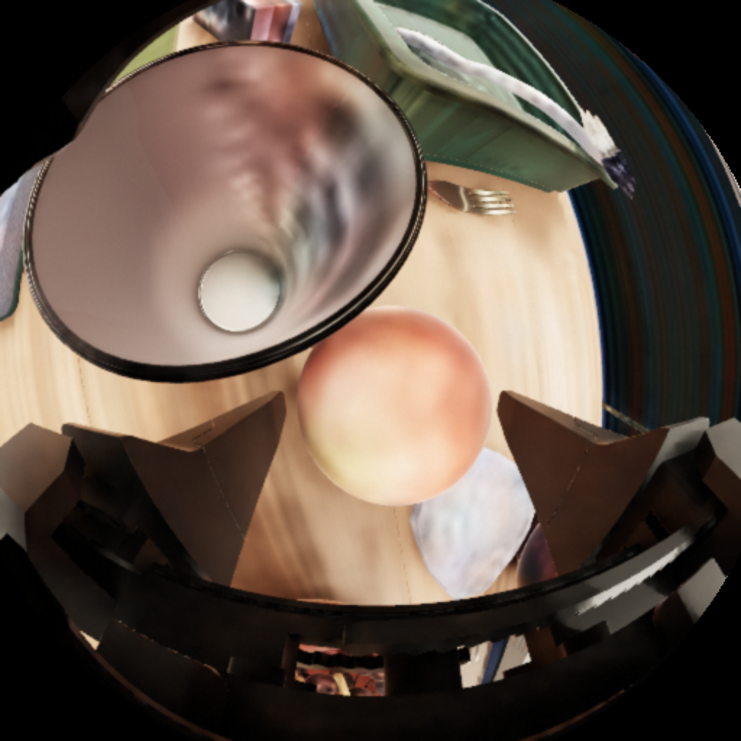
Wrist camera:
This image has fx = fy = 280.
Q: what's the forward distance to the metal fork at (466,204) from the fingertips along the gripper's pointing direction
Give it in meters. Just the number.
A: 0.109
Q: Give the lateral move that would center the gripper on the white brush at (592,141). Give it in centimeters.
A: right 14.6
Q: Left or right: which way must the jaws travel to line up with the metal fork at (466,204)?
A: right
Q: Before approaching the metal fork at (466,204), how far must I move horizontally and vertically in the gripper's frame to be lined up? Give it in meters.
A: right 0.058 / up 0.097
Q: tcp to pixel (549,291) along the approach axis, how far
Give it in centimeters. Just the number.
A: 13.0
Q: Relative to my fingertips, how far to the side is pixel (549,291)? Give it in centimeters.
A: right 14.9
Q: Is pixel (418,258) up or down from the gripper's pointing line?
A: up
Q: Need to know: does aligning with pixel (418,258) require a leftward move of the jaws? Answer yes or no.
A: No
